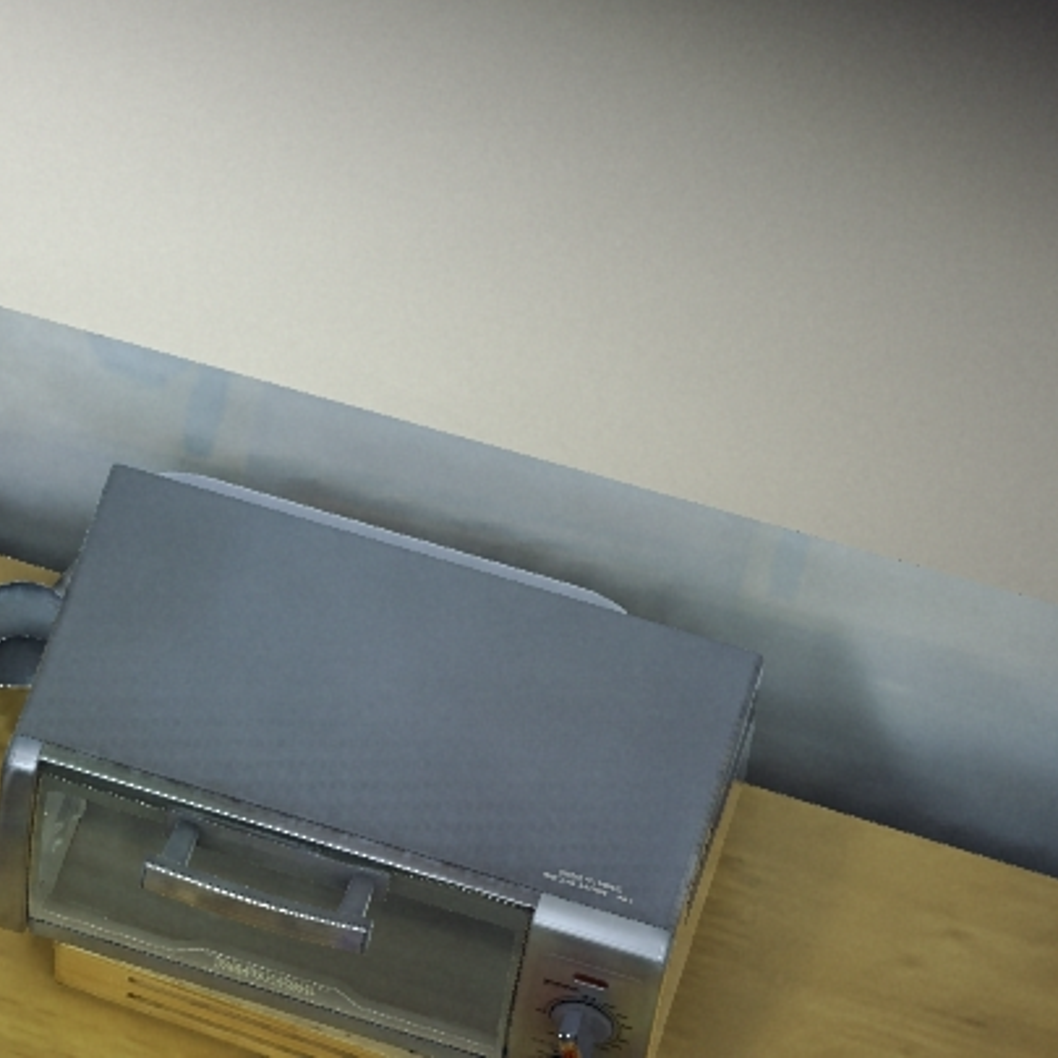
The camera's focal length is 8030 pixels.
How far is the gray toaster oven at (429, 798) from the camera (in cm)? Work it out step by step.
Actual size ≈ 39.4 cm
Endpoints: (34, 680), (710, 883)
Size in the image = √((710 − 34)² + (883 − 680)²) = 706 px
Depth = focal length × actual size / size in the image = 8030 × 39.4 / 706 = 448.1 cm
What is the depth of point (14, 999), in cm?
468.0
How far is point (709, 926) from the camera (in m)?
4.70
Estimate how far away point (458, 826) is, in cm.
446.0
